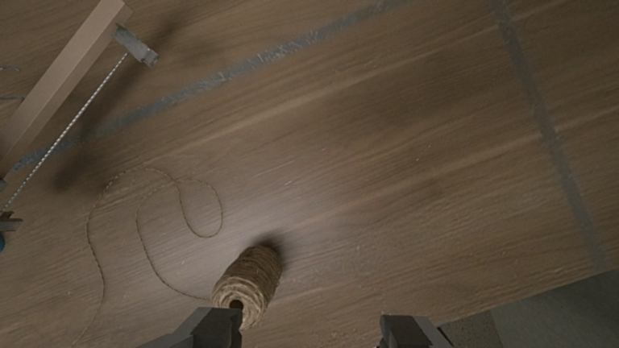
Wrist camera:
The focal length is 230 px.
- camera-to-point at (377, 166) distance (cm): 34.9
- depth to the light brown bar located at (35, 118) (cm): 26.8
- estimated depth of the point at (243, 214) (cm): 36.0
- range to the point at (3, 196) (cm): 37.9
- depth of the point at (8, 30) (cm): 37.3
